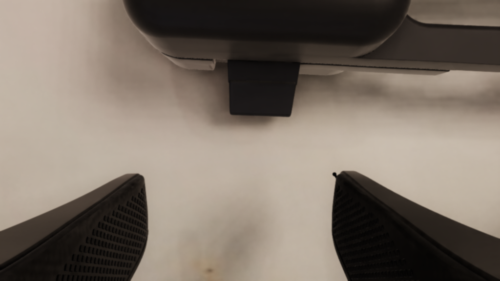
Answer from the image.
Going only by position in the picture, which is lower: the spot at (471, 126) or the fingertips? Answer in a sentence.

The fingertips are lower in the picture.

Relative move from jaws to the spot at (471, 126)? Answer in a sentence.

The move is 4.0 in right, 0.3 in up and 1.8 in forward.

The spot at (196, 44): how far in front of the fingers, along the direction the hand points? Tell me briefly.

0.6 in ahead.

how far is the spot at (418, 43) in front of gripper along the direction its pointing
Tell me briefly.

Around 0.8 in to go.

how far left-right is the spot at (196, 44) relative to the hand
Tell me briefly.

Estimate: 0.5 in left.

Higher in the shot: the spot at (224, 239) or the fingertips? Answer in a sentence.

In the shot, the fingertips appear higher than the spot at (224, 239).

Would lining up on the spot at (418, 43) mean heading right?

yes

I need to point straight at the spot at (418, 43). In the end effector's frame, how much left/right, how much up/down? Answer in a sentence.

To line the gripper up with the spot at (418, 43) in its own frame, it should move 2.3 in right and 1.8 in up.

